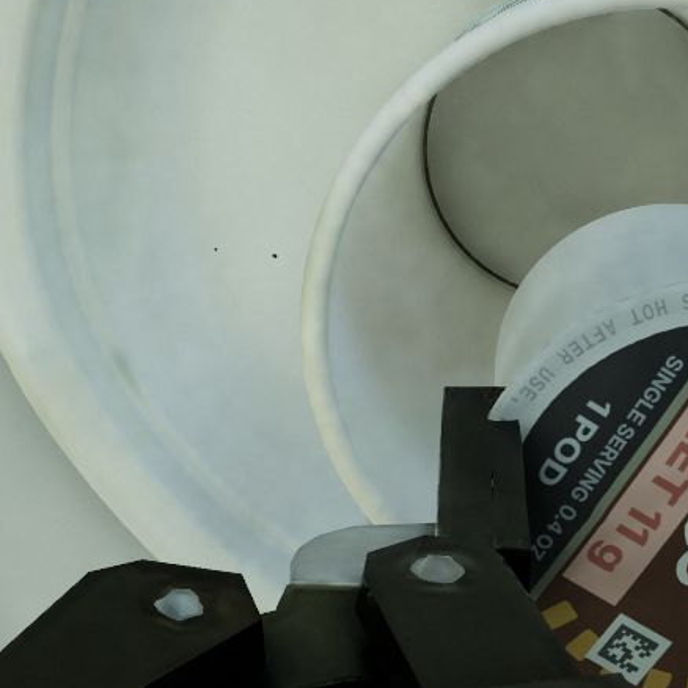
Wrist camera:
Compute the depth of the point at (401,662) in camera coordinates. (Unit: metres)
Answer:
Estimated at 0.112m.
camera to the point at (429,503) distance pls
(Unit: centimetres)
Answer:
That's 23.5cm.
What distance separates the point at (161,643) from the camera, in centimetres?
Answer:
11.3cm, roughly.
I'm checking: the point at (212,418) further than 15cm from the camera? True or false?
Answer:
true
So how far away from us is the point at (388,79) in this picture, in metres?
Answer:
I'd say 0.319m.
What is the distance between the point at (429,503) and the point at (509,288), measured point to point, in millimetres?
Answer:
Just about 95mm.
